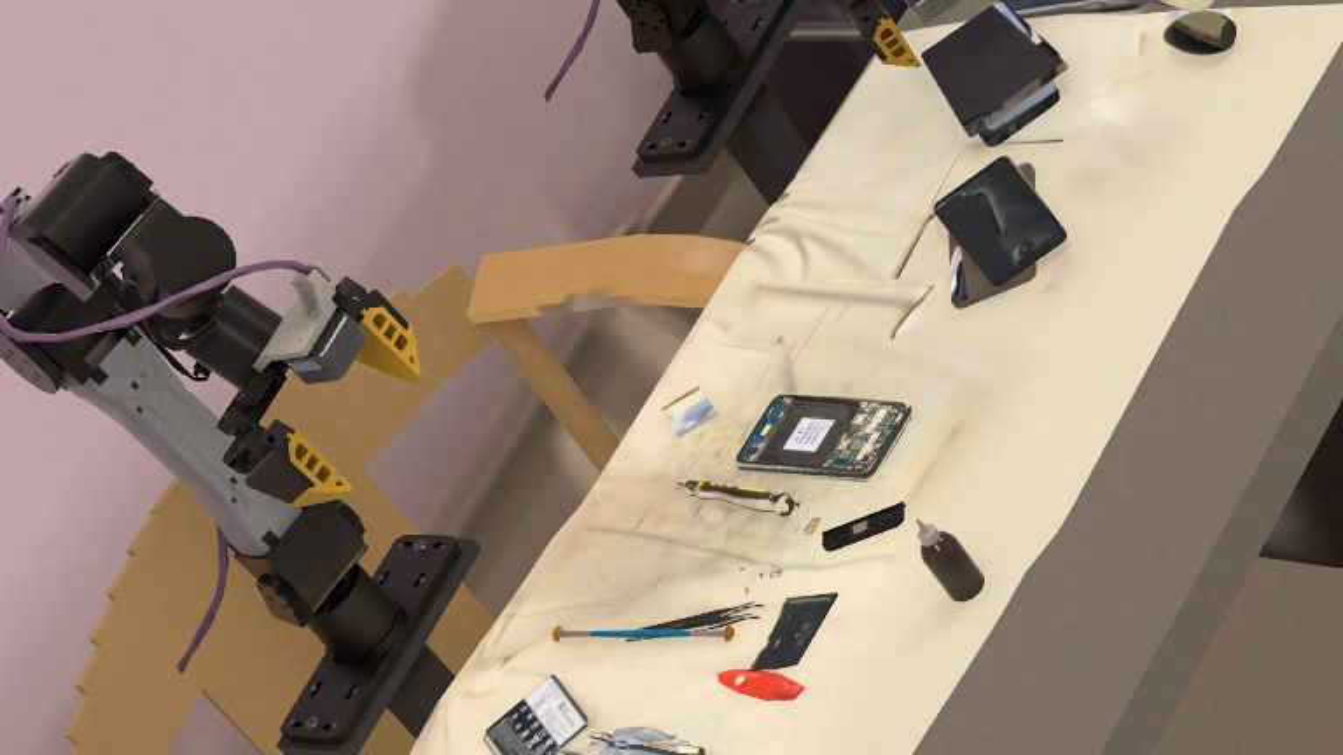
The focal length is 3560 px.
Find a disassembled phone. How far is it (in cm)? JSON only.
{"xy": [845, 450], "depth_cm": 263.7}
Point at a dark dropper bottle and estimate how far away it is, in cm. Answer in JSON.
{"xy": [957, 565], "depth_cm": 244.0}
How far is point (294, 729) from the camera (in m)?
2.754
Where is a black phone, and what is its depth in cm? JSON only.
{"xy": [987, 217], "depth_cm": 272.5}
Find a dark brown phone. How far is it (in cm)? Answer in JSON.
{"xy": [973, 290], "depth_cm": 268.5}
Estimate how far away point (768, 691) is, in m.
2.502
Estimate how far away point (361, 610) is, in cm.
274.2
